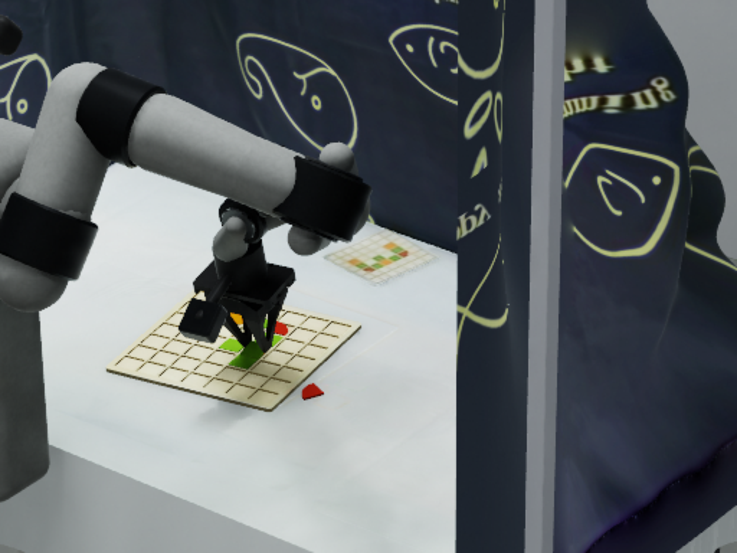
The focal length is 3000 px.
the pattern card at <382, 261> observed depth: 12 ft
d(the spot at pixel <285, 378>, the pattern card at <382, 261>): 1 ft
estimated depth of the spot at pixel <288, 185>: 10 ft
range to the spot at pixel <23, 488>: 11 ft
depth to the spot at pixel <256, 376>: 11 ft
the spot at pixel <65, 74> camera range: 10 ft
